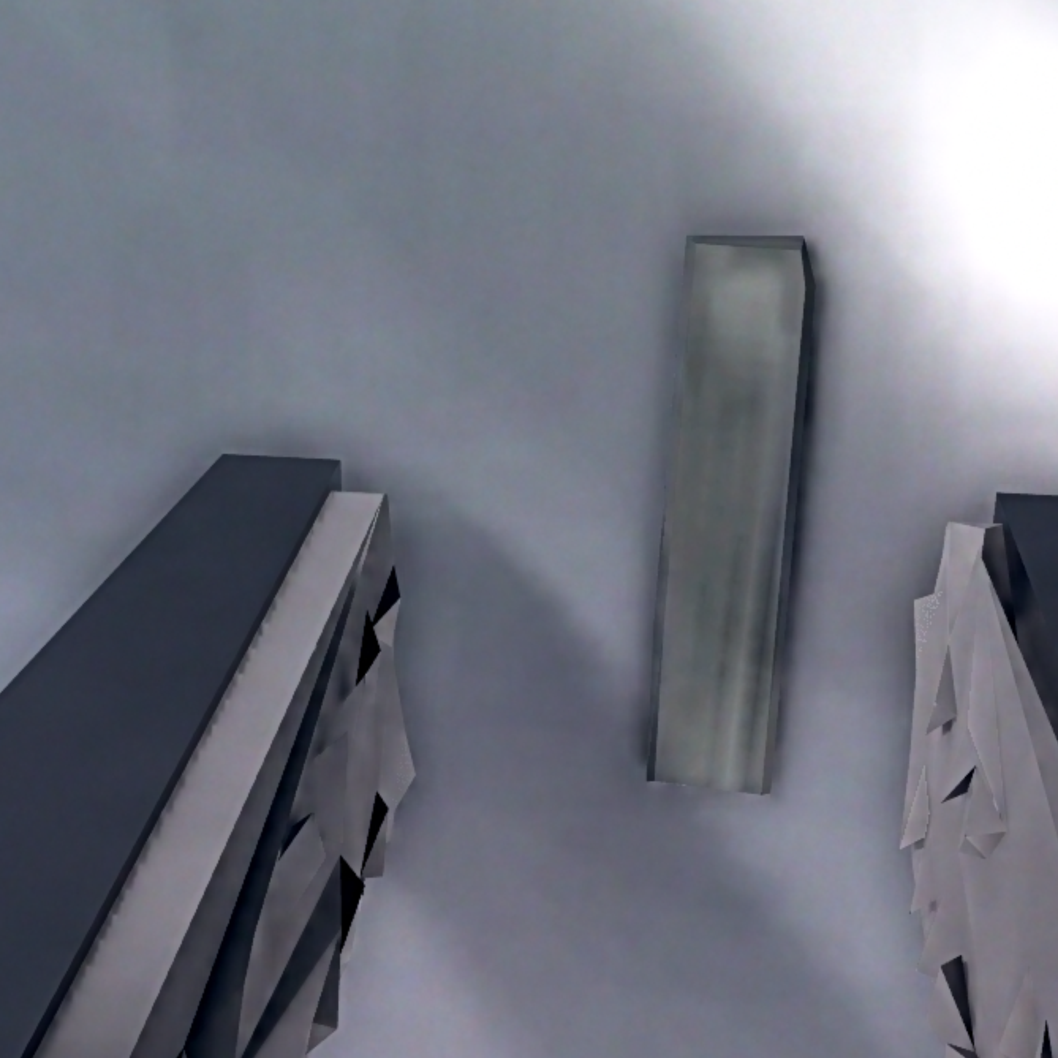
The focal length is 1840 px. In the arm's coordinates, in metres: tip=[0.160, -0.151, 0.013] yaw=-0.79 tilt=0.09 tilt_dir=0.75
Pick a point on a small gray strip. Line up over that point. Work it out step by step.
Small gray strip: at (709, 527)
Going straight down, the gripper lands at: (665, 603)
Gap right in the image: about 0.002 m
Gap up in the image: about 0.004 m
Image right, in the arm's axes = (cos(yaw), sin(yaw)) = (cos(-0.79), sin(-0.79)) = (0.704, -0.710)
Image up, in the arm's axes = (-sin(yaw), cos(yaw)) = (0.710, 0.704)
Move = gap right * image right + gap up * image up = 0.002 * (0.704, -0.710) + 0.004 * (0.710, 0.704) = (0.004, 0.001) m
Target = tip + move = (0.160, -0.151) + (0.004, 0.001) = (0.164, -0.150) m
Length of the move = sqrt(0.004^2 + 0.001^2) = 0.004 m
Lined up already (within 0.02 m)? 0.004 < 0.02, so yes
